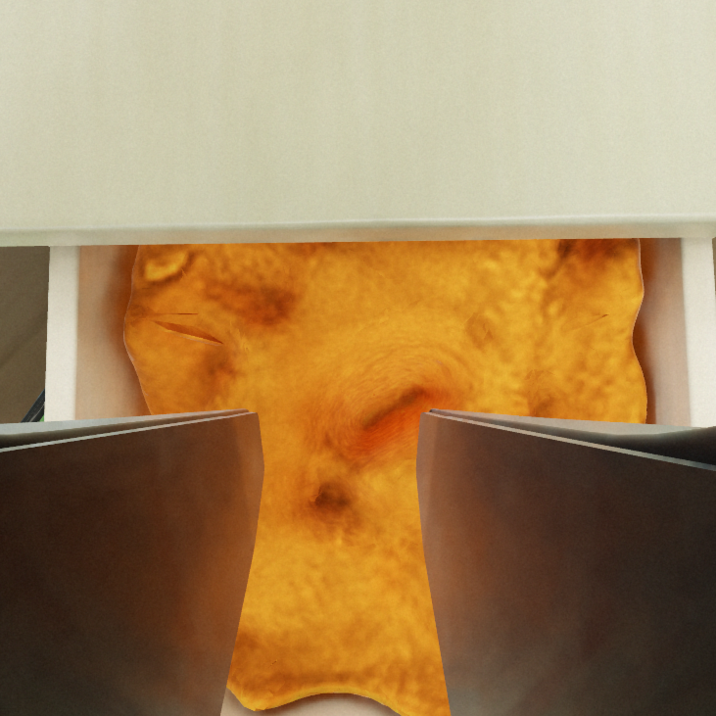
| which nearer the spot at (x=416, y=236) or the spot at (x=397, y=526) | spot at (x=416, y=236) |
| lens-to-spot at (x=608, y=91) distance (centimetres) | 9.9 |
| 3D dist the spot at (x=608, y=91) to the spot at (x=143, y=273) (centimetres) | 8.5 |
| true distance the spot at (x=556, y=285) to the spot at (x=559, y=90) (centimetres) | 3.9 |
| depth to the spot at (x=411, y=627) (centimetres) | 13.1 |
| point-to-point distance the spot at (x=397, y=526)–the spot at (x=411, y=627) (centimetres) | 1.9 |
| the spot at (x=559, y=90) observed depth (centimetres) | 9.9 |
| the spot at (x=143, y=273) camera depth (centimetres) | 12.7 |
